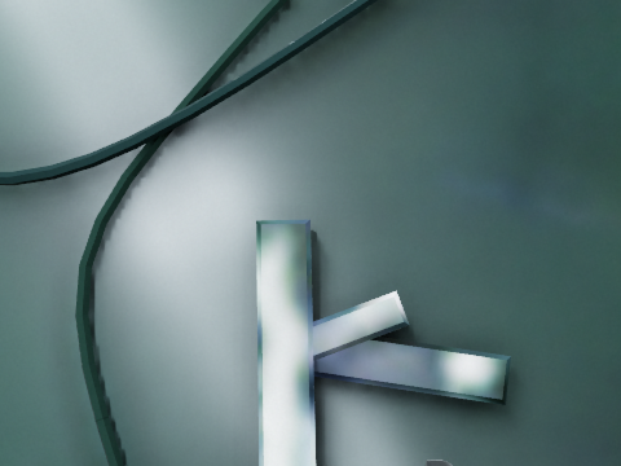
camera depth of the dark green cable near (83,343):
13.9 cm.
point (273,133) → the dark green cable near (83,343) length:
4.8 cm.
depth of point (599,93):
14.8 cm.
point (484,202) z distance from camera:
14.5 cm.
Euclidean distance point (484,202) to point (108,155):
6.5 cm.
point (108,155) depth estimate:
14.2 cm.
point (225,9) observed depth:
15.1 cm.
